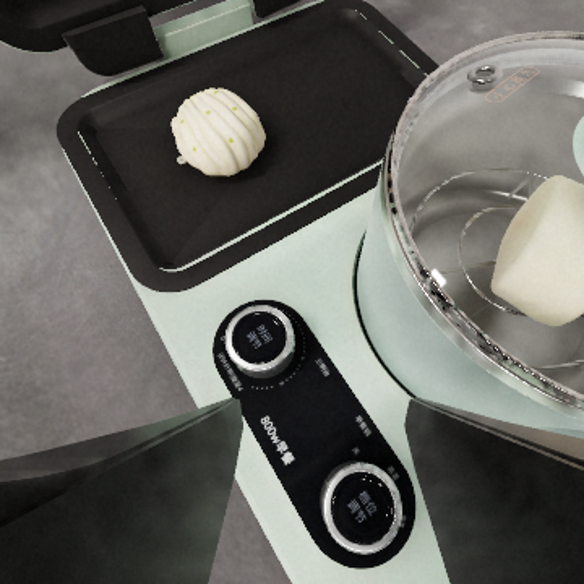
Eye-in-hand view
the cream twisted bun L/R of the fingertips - Left.
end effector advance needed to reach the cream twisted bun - 16.7 centimeters.
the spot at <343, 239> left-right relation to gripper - Right.
